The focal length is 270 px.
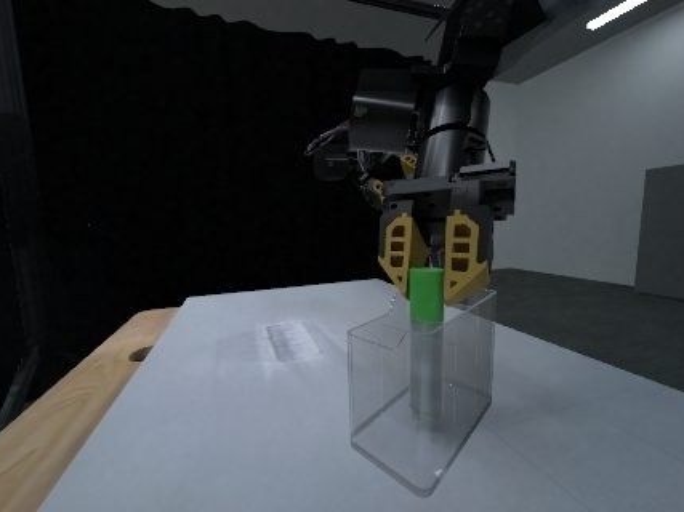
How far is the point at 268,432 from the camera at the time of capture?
21.1cm

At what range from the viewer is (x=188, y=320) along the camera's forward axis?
1.514ft

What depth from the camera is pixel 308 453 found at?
193 mm

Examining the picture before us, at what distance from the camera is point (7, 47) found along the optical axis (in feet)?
2.901

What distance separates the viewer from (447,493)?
16.9 centimetres

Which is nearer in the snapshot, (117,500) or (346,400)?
(117,500)

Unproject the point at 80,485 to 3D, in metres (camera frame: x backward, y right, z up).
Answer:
(-0.161, -0.168, -0.148)

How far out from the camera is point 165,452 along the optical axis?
189 mm

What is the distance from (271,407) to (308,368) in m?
0.071

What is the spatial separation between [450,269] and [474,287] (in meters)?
0.023

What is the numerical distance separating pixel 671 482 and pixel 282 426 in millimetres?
248

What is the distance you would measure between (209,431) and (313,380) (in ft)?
0.349

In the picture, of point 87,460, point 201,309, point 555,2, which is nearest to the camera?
point 87,460

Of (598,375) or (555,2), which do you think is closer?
(555,2)

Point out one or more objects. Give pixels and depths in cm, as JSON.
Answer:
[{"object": "highlighter cap", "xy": [431, 282], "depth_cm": 20.4}]

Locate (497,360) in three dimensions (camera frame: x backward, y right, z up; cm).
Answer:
(-32.9, 17.4, -12.0)

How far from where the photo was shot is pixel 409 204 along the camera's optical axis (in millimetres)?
224

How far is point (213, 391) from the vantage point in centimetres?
26.2
